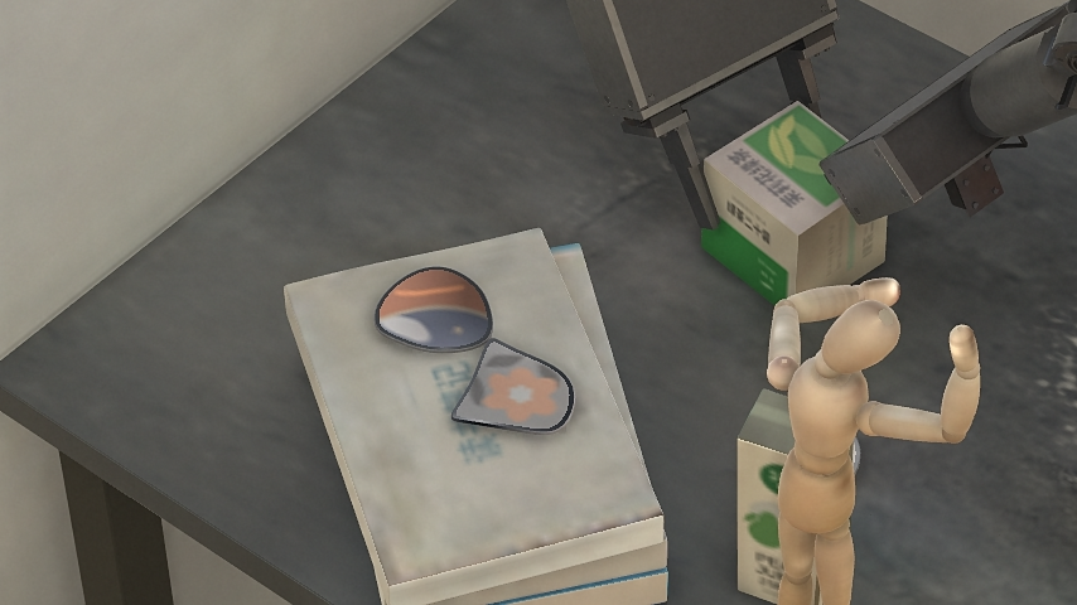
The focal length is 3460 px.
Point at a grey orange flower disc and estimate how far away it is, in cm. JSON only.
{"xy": [502, 400], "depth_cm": 190.5}
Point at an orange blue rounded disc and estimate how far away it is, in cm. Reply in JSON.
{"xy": [433, 294], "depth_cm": 196.6}
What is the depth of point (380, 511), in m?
1.857
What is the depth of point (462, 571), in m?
1.835
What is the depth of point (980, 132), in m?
1.930
